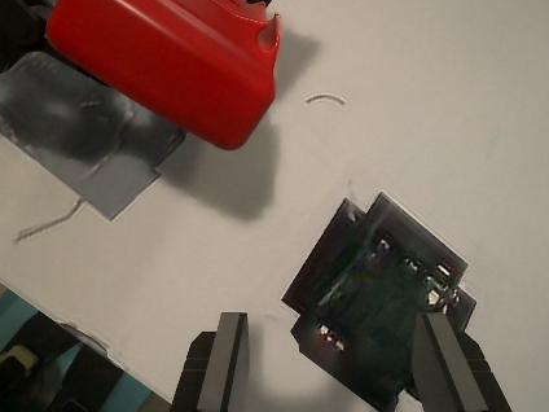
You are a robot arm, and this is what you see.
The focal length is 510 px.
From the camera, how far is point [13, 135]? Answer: 0.317 m
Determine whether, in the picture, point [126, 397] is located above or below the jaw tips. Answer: Below
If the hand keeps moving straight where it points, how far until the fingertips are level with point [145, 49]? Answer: 0.061 m
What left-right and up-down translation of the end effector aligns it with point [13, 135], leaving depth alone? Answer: Left: 0.186 m and up: 0.004 m
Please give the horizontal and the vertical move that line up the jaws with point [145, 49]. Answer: Left: 0.060 m and up: 0.072 m
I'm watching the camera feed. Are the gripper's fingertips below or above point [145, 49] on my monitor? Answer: Below
